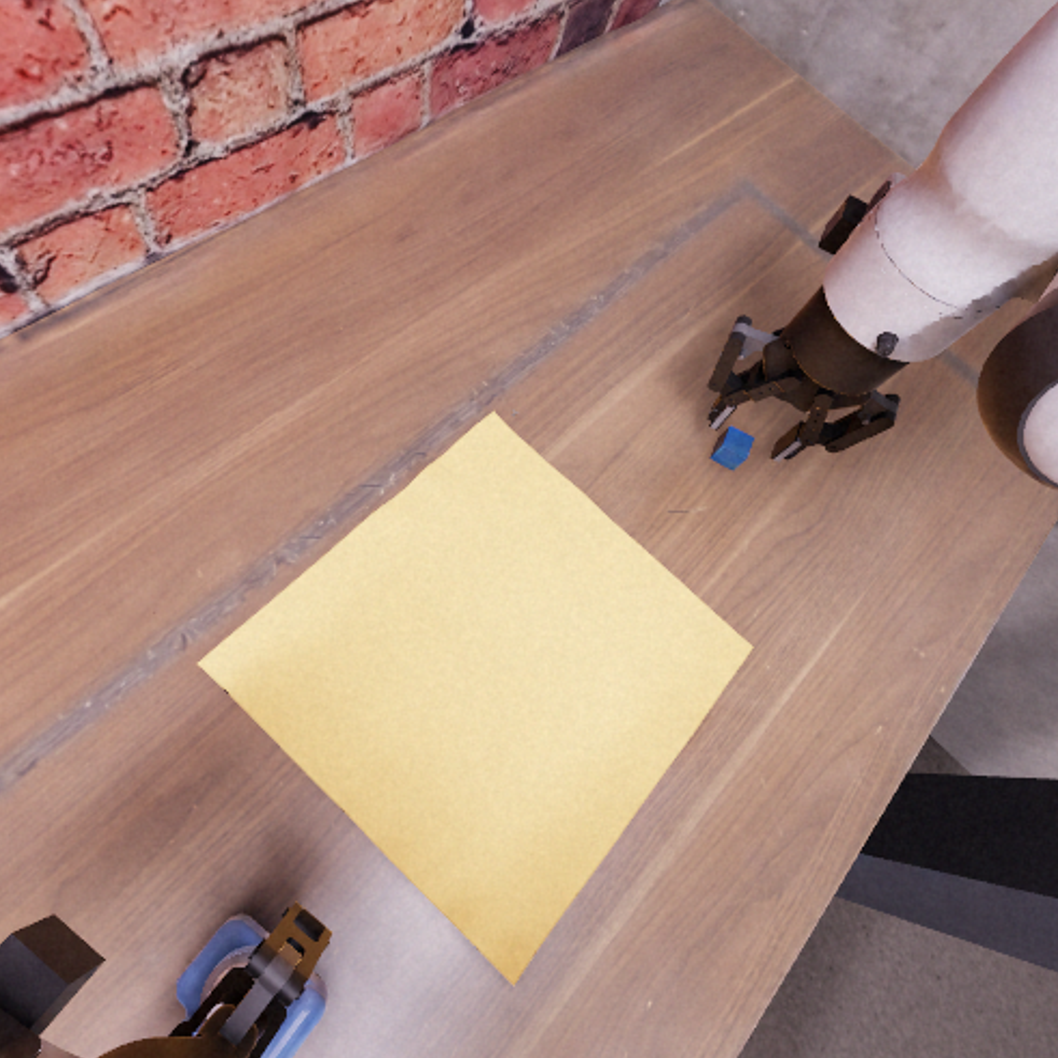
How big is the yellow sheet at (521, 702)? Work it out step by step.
True span ≈ 30.1 cm
Edge pixels: (352, 530), (633, 816)
Apparent span = √((633 − 352)² + (816 − 530)²) = 401 px
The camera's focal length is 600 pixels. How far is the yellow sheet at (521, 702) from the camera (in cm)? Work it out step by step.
Depth = focal length × true span / apparent span = 600 × 30.1 / 401 = 45.0 cm
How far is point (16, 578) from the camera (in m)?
0.418
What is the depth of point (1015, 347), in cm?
24.5
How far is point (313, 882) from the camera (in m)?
0.391
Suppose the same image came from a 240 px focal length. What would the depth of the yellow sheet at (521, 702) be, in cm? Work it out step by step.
Depth = focal length × true span / apparent span = 240 × 30.1 / 401 = 18.0 cm
